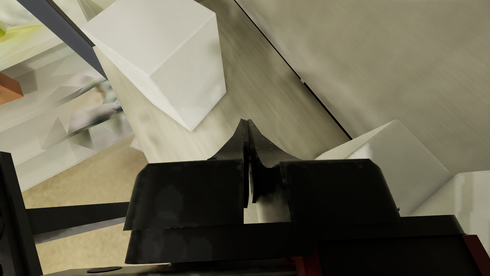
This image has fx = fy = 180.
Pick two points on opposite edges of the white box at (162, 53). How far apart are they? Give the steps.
True span ≈ 12.7 cm
Endpoints: (132, 83), (208, 8)
Span in the image = √((208 − 132)² + (83 − 8)²) = 107 px
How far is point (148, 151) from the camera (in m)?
0.28
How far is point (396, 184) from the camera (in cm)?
13.7
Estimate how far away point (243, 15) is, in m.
0.38
